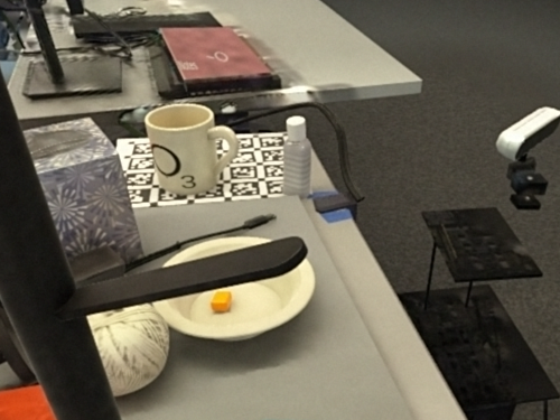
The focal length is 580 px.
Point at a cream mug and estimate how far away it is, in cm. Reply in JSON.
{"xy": [171, 150], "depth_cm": 72.5}
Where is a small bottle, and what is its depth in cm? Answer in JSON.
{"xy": [301, 152], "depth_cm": 72.5}
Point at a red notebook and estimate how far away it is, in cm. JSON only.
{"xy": [199, 65], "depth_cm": 106.4}
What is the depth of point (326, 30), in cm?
142.5
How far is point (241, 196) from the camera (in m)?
0.766
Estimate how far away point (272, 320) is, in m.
0.505
